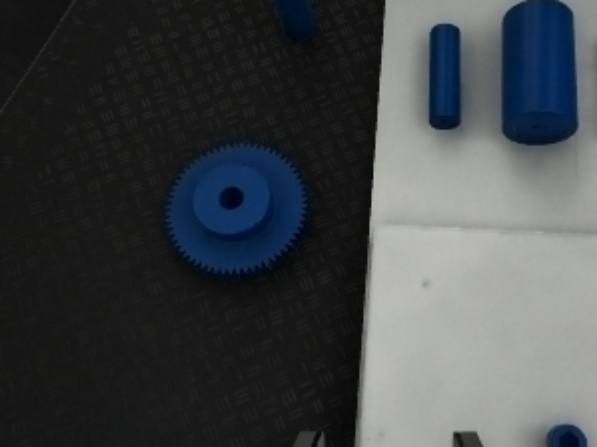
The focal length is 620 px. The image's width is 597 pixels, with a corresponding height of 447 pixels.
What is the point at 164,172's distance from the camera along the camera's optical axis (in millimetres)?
304

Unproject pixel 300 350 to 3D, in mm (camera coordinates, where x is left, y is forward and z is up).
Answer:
(-2, 268, -54)

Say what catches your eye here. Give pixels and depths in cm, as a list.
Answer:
- large blue gear (232, 246): 27.6 cm
- thin blue cylinder (446, 74): 27.4 cm
- large blue cylinder (554, 90): 24.5 cm

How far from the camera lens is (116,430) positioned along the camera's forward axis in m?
0.270

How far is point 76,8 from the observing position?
336 mm

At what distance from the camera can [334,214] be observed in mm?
285

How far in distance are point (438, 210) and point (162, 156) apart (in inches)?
5.26

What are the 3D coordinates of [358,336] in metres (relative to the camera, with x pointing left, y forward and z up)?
(-0.027, 0.266, -0.048)

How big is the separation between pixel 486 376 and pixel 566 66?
13.5 centimetres

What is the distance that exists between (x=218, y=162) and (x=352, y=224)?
2.65 inches

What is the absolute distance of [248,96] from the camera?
0.310 meters

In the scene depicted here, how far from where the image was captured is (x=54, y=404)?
278 mm

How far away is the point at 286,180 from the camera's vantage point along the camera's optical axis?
0.925 feet

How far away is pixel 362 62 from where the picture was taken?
307 millimetres
